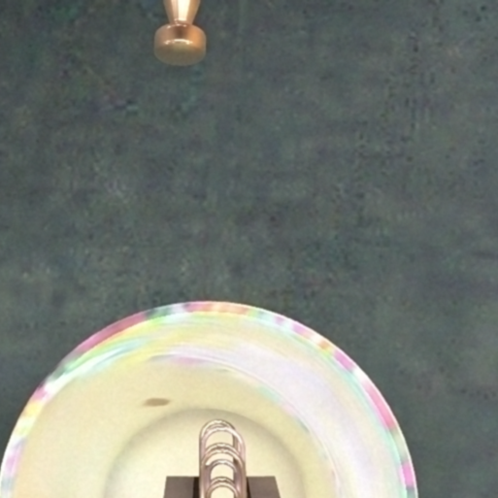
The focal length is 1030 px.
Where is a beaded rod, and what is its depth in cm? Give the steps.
Position in the image: (182, 45)
Opposite edges: (155, 33), (204, 33)
Apparent size = 204 - 155 = 49 px
Physical size ≈ 1.1 cm
Distance from the camera = focal length · physical size / apparent size = 1030 · 1.1 / 49 = 23.1 cm
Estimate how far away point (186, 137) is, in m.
0.30
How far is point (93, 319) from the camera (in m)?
0.29
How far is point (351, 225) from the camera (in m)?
0.29
